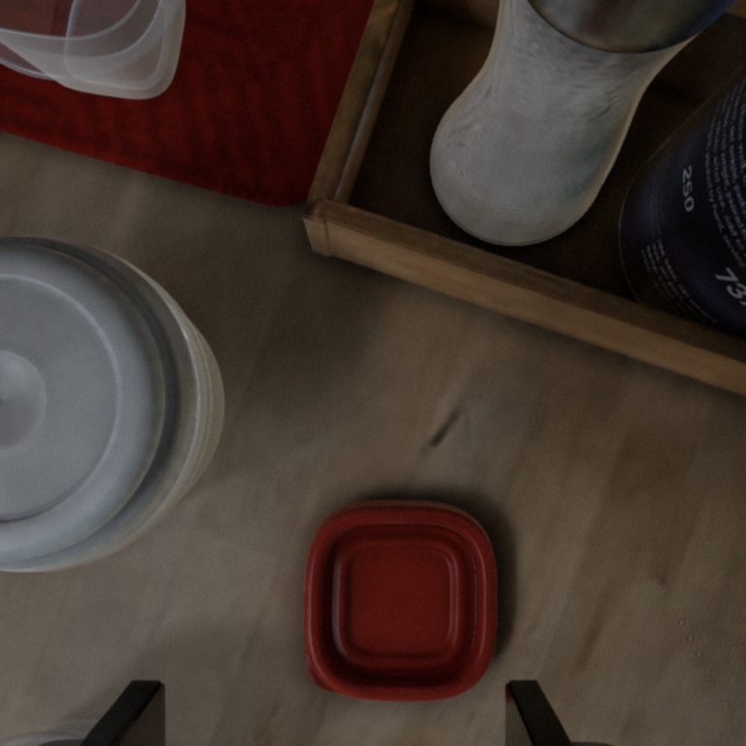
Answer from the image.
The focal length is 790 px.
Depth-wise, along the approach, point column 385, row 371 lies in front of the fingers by 9.4 centimeters.
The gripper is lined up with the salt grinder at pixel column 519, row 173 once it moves 4.9 centimeters right and 13.6 centimeters up.
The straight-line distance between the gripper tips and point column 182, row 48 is 22.9 centimeters.
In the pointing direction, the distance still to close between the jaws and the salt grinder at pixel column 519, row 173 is 2.9 centimeters.
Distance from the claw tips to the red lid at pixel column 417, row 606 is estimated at 8.7 centimeters.
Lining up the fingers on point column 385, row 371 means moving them 1.3 centimeters right and 8.0 centimeters up.
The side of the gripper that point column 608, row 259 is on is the right.
